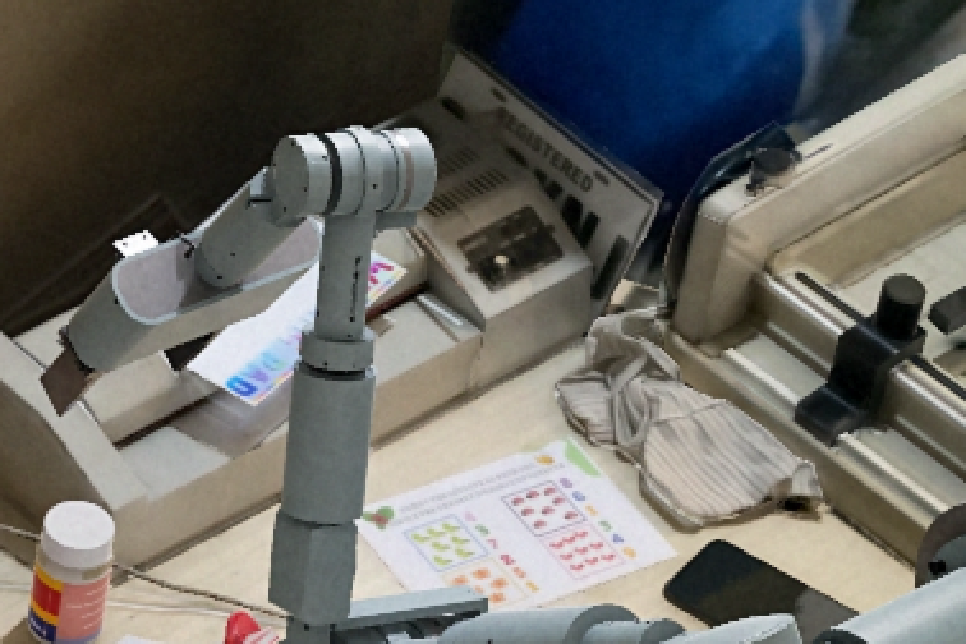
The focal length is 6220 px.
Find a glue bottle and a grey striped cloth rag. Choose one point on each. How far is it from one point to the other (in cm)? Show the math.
Glue bottle: at (62, 596), depth ≈ 460.5 cm
Grey striped cloth rag: at (647, 407), depth ≈ 487.5 cm
Offset in the image plane ≈ 47.7 cm
Depth offset = 487.5 - 460.5 = 27.0 cm
Straight-line distance = √(offset in the image plane² + depth offset²) = √(47.7² + 27.0²) = 54.8 cm
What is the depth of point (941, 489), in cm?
481.6
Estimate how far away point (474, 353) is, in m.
4.88
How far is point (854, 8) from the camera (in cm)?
502.6
